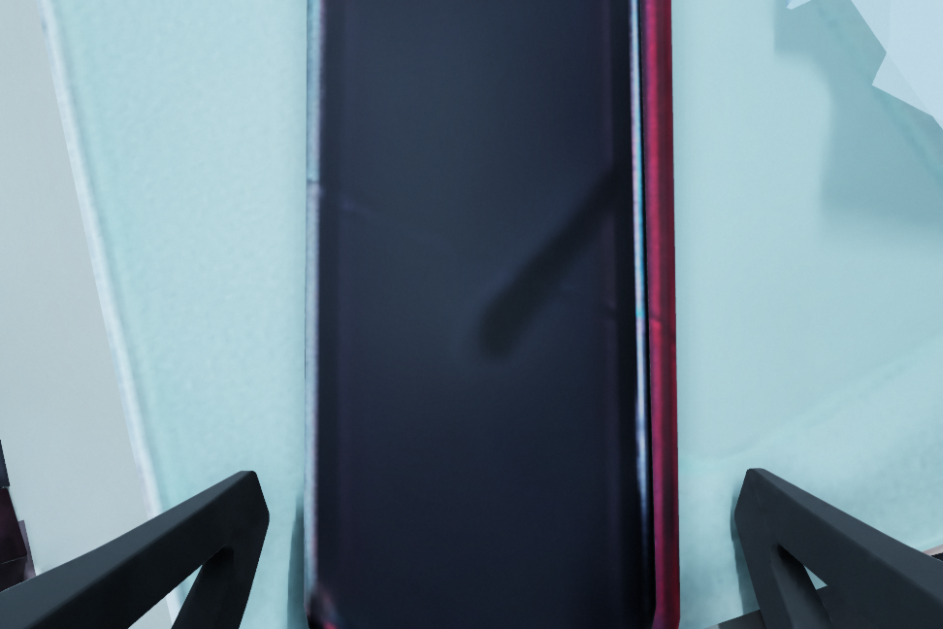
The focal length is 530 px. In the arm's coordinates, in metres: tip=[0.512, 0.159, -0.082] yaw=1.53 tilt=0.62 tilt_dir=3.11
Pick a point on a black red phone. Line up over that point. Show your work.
Black red phone: pixel (457, 385)
Spot straight below the gripper: (500, 488)
Error right in the image ≈ -0.009 m
Error up in the image ≈ 0.023 m
Image right, in the arm's axes = (cos(yaw), sin(yaw)) = (cos(1.53), sin(1.53)) = (0.041, 0.999)
Image up, in the arm's axes = (-sin(yaw), cos(yaw)) = (-0.999, 0.041)
Move = error right · image right + error up · image up = -0.009 · (0.041, 0.999) + 0.023 · (-0.999, 0.041) = (-0.023, -0.008) m
Target = tip + move = (0.512, 0.159) + (-0.023, -0.008) = (0.489, 0.151) m
Distance to move = √((-0.023)² + (-0.008)²) = 0.024 m
Lined up before moving (within 0.02 m)? 0.024 ≥ 0.02, so no
